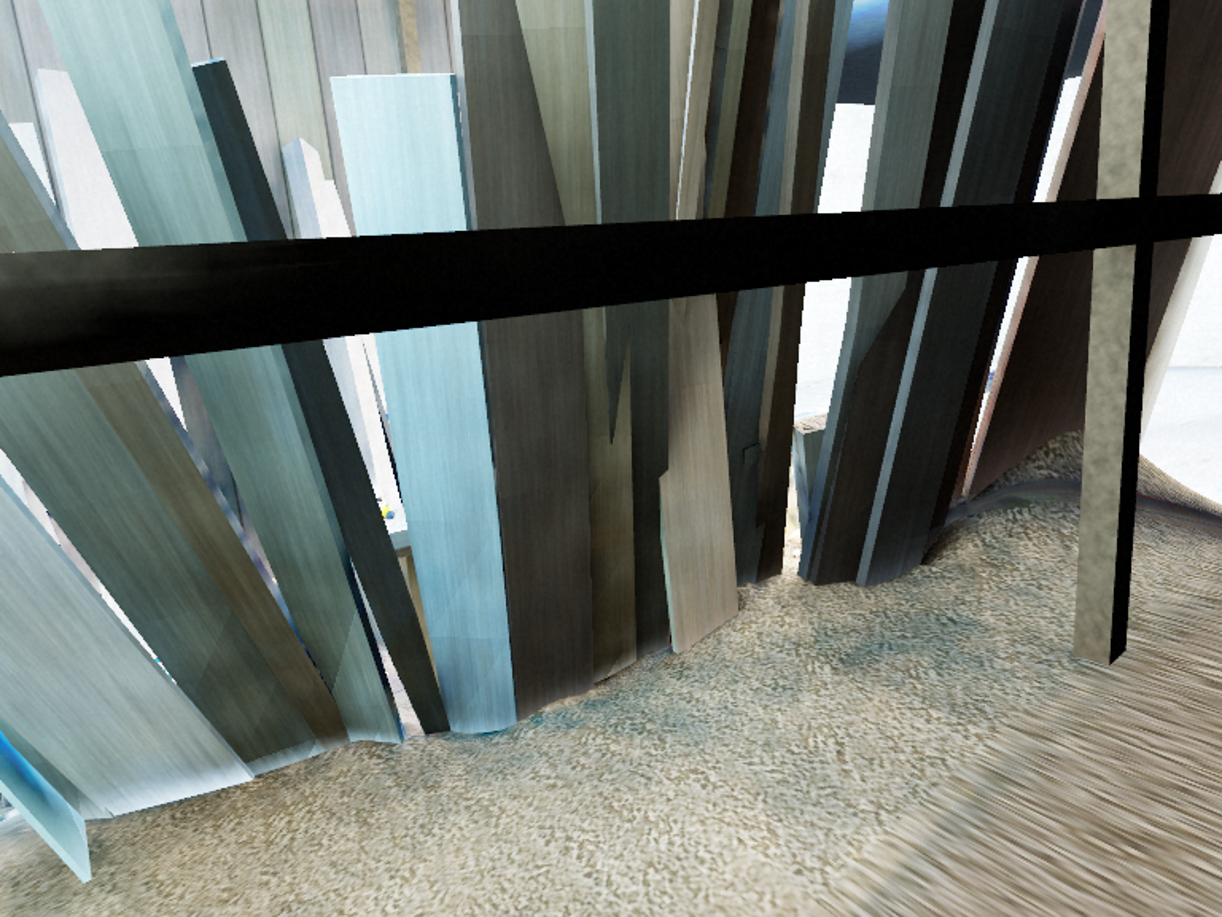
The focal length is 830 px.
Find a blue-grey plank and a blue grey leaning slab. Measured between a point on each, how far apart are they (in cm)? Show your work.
Blue-grey plank: at (805, 465), depth ≈ 204.5 cm
Blue grey leaning slab: at (462, 612), depth ≈ 187.5 cm
Offset in the image plane ≈ 87.9 cm
Depth offset = 204.5 - 187.5 = 17.0 cm
Total distance = sqrt(offset in the image plane^2 + depth offset^2) = sqrt(87.9^2 + 17.0^2) = 89.5 cm
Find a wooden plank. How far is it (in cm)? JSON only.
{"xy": [767, 46], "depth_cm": 161.1}
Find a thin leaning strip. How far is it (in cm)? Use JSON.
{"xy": [342, 443], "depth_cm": 152.9}
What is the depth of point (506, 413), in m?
1.643
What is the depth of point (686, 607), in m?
2.048
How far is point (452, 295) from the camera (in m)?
0.738
